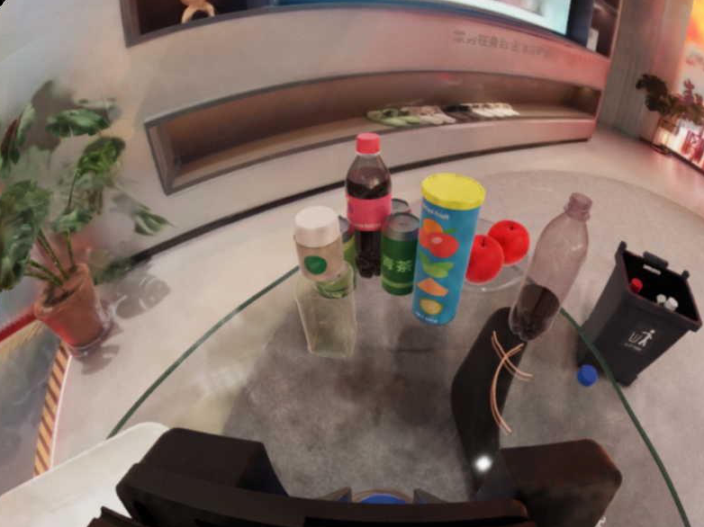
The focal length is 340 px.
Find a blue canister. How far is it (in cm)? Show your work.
Pixel: (439, 296)
Endpoints: (416, 258), (467, 267)
Apparent size = sqrt((467 - 416)^2 + (267 - 258)^2) = 52 px
True size: about 6.4 cm
Distance from the camera = focal length * true size / apparent size = 340 * 6.4 / 52 = 41.8 cm
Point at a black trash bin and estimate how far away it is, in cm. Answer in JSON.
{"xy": [651, 326], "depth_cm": 65.0}
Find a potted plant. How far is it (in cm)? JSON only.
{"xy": [88, 327], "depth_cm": 80.8}
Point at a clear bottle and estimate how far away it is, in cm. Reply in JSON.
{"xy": [555, 272], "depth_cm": 35.4}
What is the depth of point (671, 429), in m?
0.698
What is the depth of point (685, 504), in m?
0.532
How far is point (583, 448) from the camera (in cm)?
4.6
